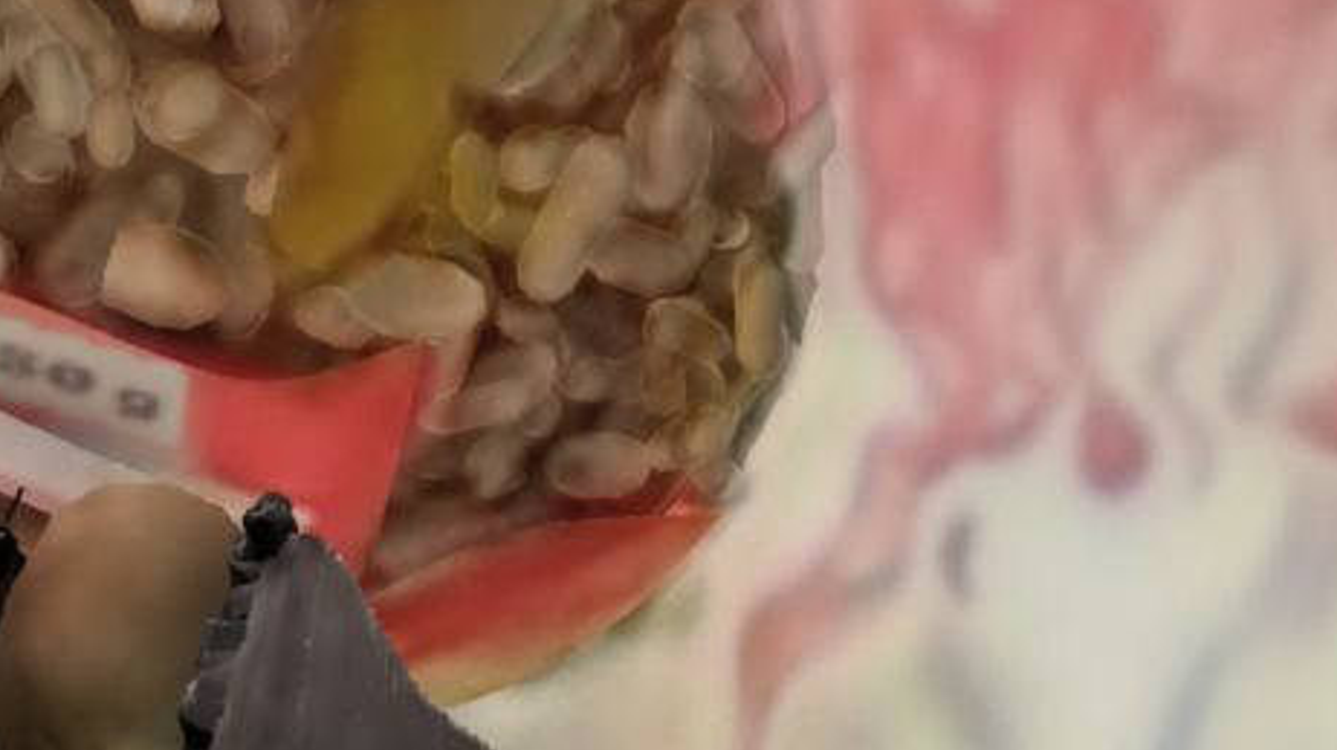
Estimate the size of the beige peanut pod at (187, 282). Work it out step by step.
Physical size ≈ 1.8 cm
Opposite edges: (107, 262), (231, 293)
Apparent size = √((231 - 107)² + (293 - 262)²) = 128 px
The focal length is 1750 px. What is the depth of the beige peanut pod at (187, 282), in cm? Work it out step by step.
Depth = focal length × physical size / apparent size = 1750 × 1.8 / 128 = 24.6 cm
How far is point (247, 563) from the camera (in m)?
0.087
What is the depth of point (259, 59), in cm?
25.3
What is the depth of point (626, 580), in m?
0.271
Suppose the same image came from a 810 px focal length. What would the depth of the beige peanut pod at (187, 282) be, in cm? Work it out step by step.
Depth = focal length × physical size / apparent size = 810 × 1.8 / 128 = 11.4 cm
